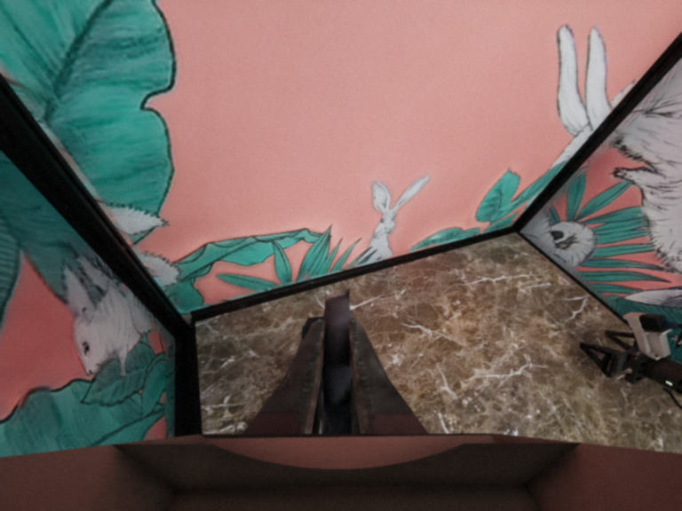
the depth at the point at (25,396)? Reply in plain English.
Its depth is about 21.3 centimeters.
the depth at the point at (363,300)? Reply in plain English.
Its depth is about 64.9 centimeters.
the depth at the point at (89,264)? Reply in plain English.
Its depth is about 34.0 centimeters.
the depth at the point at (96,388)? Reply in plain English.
Its depth is about 29.9 centimeters.
